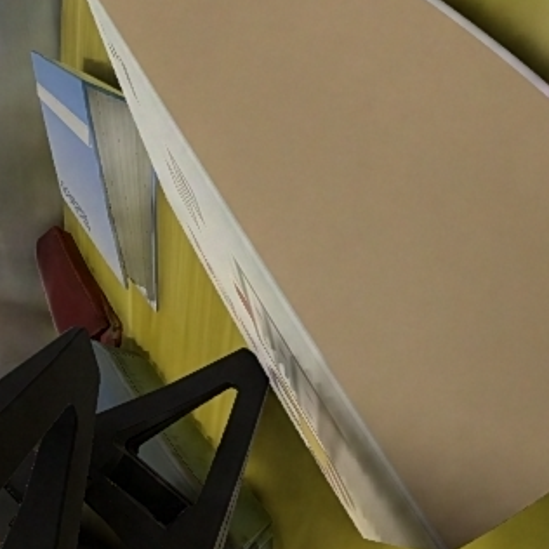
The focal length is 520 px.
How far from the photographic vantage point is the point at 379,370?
0.225ft

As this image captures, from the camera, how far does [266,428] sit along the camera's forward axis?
0.736 ft

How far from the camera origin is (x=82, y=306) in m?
0.40

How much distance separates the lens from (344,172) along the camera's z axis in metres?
0.08

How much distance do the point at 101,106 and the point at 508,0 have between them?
0.636 feet

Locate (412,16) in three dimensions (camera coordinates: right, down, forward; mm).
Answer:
(22, -40, 73)

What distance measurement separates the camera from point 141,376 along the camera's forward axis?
0.33 m

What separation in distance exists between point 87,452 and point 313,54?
0.08 m

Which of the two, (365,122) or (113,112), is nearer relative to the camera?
(365,122)

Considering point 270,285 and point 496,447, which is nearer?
point 496,447

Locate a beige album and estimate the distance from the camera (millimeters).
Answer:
[388,230], 71 millimeters

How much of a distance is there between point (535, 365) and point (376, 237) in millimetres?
28

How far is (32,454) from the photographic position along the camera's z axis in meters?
0.13

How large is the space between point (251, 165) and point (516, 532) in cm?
11.6

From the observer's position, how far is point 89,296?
39.9 centimetres

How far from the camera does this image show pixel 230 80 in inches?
3.59

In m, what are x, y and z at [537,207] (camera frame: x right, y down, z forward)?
(0.033, -0.008, 0.060)
